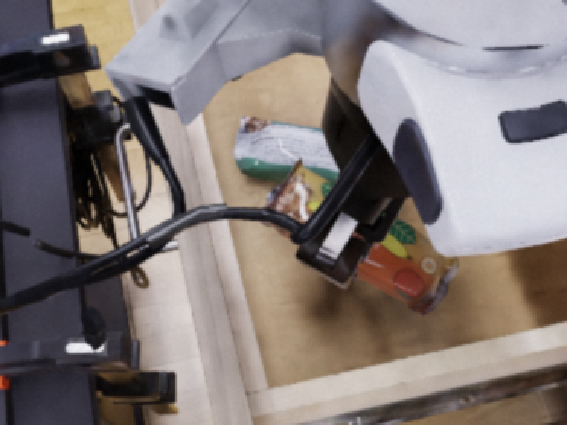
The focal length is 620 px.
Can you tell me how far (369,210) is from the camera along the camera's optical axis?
285 mm

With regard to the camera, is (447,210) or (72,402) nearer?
(447,210)

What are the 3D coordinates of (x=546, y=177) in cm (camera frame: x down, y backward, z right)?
(-1.0, -18.8, 7.5)

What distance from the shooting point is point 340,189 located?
8.86 inches

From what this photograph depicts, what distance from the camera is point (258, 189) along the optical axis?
48.1cm

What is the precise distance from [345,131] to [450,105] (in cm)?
7.7

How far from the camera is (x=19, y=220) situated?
370 mm

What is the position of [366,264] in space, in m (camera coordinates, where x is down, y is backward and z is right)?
(0.032, -0.380, 0.049)

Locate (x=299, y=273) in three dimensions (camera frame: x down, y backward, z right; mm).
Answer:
(45, -452, 11)

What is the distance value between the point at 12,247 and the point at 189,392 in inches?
30.98

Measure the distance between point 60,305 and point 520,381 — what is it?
0.955 ft

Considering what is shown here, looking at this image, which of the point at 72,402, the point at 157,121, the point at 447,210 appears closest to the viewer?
the point at 447,210

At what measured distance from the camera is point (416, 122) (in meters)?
0.192

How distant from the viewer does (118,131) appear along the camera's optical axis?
45.6cm

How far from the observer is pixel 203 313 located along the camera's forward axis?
0.325 meters

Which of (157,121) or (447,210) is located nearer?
(447,210)

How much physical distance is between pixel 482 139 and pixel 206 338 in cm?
18.4

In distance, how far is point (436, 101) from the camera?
18.9 centimetres

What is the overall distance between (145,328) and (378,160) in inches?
37.75

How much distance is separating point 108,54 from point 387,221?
4.068 feet

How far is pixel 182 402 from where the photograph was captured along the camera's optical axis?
1079 mm

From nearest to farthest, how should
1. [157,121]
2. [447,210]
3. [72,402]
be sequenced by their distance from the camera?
[447,210] → [72,402] → [157,121]
